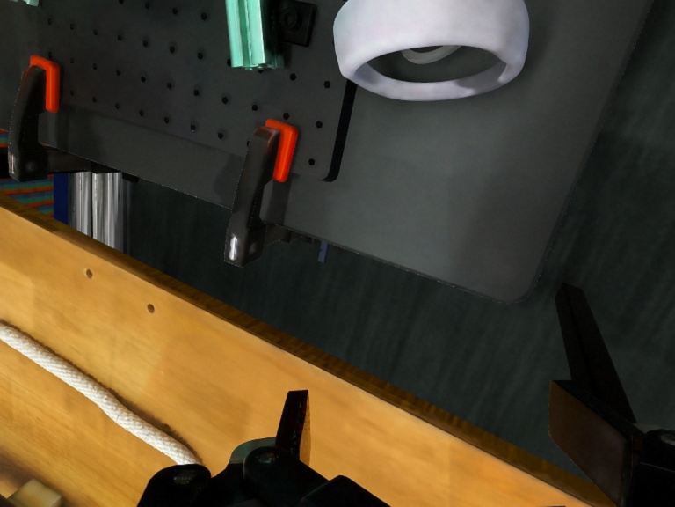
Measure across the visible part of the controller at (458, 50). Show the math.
True size ≈ 8.9 cm
Edge pixels: (335, 50), (527, 50)
Size in the image = 527 − 335 = 192 px
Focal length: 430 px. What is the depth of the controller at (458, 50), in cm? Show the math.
Depth = focal length × true size / size in the image = 430 × 8.9 / 192 = 19.9 cm
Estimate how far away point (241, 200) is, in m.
0.287
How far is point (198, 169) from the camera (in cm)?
34.5
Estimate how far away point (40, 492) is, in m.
0.552
